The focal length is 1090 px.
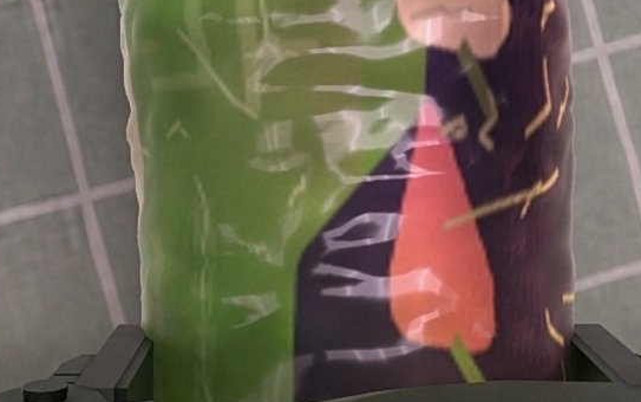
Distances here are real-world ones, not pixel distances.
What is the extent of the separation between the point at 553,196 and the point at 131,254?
0.359ft

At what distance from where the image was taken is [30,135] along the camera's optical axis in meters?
0.23

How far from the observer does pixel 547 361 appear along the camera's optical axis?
0.14 meters

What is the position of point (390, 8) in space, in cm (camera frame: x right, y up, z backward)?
(0.9, 2.4, -13.4)

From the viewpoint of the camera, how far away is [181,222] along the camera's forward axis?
0.14 metres

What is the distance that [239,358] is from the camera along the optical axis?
138 millimetres

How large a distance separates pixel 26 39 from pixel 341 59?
11.5 centimetres

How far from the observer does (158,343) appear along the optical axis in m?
0.15

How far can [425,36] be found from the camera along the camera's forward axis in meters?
0.13

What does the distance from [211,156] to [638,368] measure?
6.0 centimetres

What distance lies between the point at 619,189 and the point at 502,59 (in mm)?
111

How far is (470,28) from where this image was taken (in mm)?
136

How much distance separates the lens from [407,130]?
0.13 meters

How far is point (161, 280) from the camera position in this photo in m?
0.15

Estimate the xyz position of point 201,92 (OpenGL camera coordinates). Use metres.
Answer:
(-0.015, 0.014, -0.141)

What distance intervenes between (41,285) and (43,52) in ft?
0.16

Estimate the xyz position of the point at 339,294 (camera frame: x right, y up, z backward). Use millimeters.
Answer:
(2, -12, -135)
